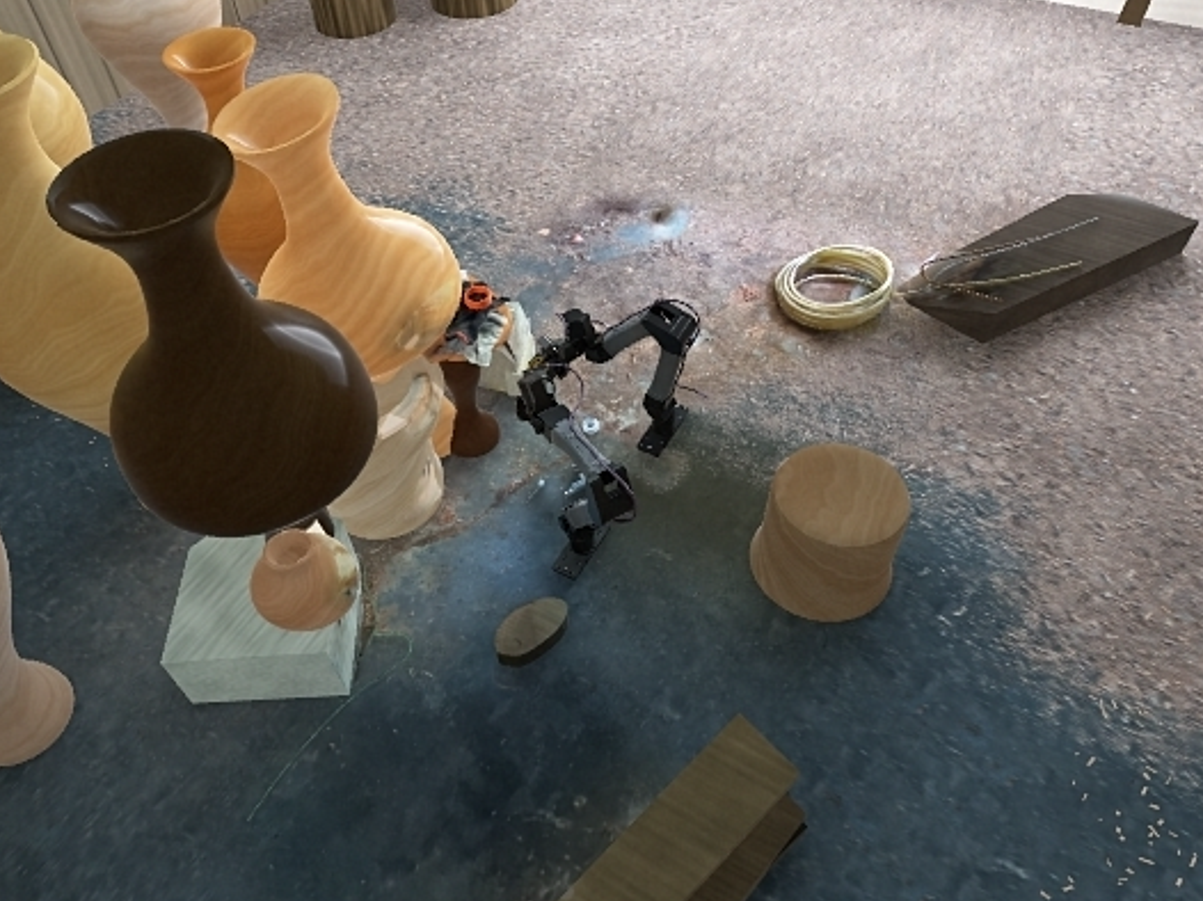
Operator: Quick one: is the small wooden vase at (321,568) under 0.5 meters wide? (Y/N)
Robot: Y
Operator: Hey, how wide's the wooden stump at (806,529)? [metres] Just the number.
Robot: 0.29
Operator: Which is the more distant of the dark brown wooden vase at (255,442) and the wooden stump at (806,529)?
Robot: wooden stump
